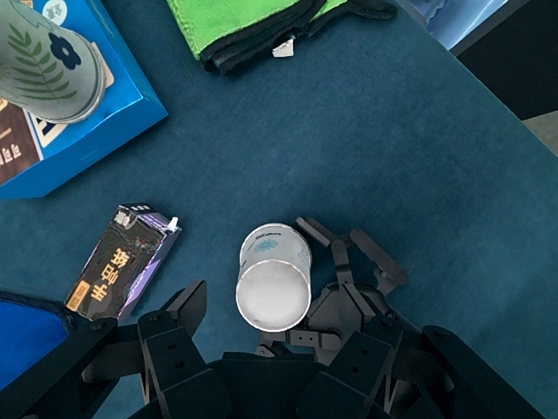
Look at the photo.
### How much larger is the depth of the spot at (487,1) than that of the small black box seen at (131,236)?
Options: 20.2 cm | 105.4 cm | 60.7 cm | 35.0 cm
35.0 cm

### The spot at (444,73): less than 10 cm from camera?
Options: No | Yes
No

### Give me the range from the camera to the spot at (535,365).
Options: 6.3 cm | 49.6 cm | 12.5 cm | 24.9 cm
24.9 cm

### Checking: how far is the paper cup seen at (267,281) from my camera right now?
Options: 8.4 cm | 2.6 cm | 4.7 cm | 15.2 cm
15.2 cm

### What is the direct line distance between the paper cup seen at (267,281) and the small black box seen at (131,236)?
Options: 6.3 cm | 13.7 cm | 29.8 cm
13.7 cm

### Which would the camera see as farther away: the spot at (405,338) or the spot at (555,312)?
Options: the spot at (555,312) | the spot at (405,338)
the spot at (555,312)

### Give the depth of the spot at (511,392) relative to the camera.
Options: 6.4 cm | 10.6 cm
6.4 cm

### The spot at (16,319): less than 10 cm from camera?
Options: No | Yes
No

